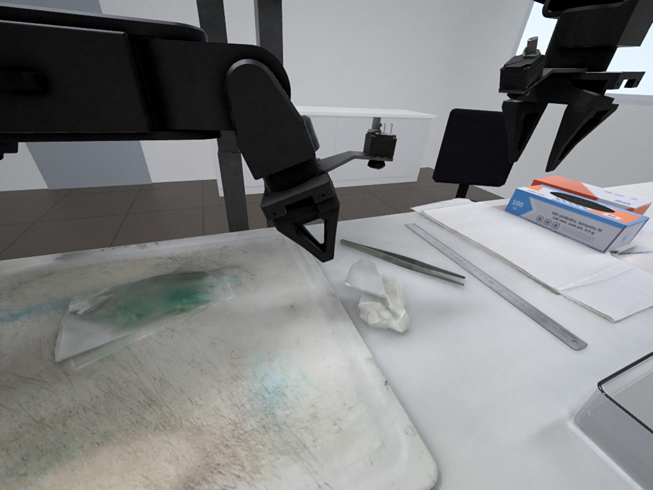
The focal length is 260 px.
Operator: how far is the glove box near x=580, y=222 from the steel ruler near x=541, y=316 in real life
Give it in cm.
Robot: 31.1 centimeters
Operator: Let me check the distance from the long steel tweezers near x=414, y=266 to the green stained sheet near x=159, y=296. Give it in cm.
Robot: 35.1 centimeters
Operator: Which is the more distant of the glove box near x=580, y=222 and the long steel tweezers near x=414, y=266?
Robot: The glove box
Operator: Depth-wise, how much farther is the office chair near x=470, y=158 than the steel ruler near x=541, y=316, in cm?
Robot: 111.7 centimeters
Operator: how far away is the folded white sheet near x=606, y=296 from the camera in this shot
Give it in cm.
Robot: 38.3 centimeters
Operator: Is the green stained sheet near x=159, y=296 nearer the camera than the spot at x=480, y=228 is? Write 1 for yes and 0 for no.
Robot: 1
